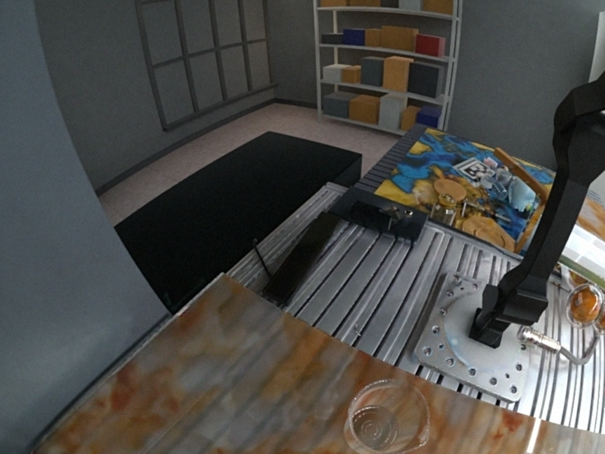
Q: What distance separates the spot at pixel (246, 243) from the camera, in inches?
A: around 28.4 inches
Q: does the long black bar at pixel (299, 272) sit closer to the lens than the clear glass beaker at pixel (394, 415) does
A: no
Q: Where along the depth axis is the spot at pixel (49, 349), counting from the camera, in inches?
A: around 11.0 inches
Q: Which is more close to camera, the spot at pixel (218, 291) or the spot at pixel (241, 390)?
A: the spot at pixel (241, 390)
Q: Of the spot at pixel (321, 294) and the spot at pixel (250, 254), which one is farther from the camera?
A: the spot at pixel (250, 254)
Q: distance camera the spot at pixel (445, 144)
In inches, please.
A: around 48.2 inches
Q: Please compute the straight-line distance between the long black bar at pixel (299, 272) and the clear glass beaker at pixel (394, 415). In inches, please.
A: around 12.3 inches
